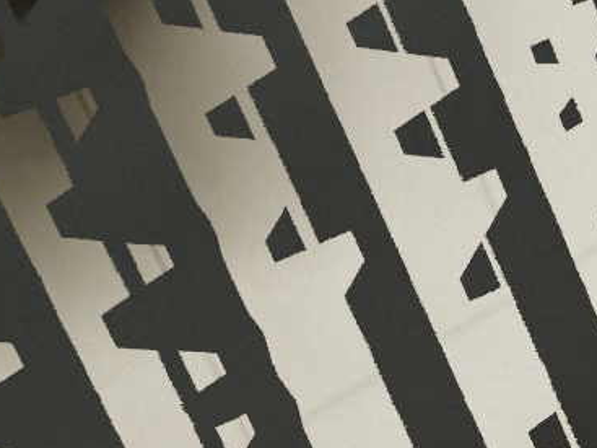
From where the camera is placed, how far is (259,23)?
840 mm

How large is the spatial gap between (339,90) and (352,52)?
3.5 centimetres

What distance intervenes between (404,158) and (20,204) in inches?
13.46

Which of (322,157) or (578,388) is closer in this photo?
(322,157)

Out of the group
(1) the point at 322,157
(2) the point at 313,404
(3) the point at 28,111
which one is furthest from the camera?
(2) the point at 313,404

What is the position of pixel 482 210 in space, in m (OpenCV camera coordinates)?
(0.165, -0.012, 1.366)

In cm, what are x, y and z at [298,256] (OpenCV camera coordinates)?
(0.0, 2.8, 130.6)

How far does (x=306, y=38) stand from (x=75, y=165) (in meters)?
0.523

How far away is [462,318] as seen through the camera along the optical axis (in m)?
1.364

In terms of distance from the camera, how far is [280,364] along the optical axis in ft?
4.280

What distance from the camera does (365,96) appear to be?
1320 millimetres

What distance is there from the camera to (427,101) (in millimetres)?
1341

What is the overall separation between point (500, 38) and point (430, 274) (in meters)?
0.221

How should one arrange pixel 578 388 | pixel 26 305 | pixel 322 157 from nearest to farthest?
pixel 26 305
pixel 322 157
pixel 578 388

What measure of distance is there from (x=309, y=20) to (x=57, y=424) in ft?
1.907

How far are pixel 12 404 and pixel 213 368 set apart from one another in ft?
1.607

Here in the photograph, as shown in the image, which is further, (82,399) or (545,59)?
(545,59)

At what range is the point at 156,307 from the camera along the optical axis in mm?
827

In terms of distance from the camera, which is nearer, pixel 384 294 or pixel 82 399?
pixel 82 399

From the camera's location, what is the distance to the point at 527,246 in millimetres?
906

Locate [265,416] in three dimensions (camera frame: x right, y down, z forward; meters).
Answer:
(-0.018, 0.108, 0.852)

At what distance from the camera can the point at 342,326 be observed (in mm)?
1323

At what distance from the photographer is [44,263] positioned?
4.027 ft
